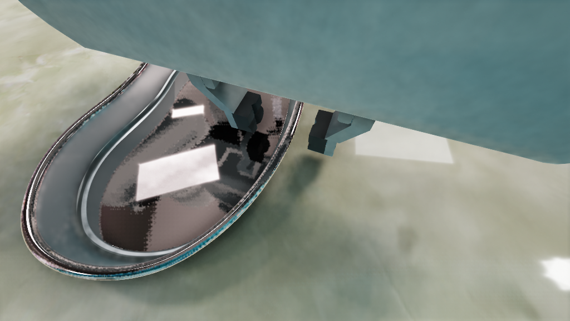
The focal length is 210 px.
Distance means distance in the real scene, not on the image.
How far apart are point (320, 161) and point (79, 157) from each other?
0.481 feet

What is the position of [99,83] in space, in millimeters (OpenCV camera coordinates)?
(-157, -65, 174)

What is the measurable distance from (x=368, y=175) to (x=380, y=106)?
0.069 meters

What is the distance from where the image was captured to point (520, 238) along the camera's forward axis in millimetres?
102

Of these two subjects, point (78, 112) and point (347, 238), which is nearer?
point (347, 238)

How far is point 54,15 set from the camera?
80mm

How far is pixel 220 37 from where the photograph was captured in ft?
0.201

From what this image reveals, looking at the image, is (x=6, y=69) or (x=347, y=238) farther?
(x=6, y=69)

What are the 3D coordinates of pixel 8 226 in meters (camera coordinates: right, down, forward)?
(-0.157, 0.037, 0.117)

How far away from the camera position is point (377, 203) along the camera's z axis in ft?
0.373

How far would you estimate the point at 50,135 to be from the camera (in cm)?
14.8

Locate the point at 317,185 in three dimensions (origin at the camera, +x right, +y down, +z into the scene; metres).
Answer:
(0.019, 0.015, 0.120)

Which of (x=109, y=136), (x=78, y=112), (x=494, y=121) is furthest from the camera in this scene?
(x=78, y=112)

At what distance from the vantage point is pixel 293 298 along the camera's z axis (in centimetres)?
9.4

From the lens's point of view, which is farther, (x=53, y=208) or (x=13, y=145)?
(x=13, y=145)

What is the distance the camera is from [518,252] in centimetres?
9.9

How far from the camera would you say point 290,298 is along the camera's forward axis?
3.70 inches

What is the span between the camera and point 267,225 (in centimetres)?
11.0

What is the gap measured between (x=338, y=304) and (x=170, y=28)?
12.5 cm

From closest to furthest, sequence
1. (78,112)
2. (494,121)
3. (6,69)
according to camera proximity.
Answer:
(494,121) < (78,112) < (6,69)

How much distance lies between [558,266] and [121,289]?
206 mm

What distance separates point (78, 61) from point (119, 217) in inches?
6.95

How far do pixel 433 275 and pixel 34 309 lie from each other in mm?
187
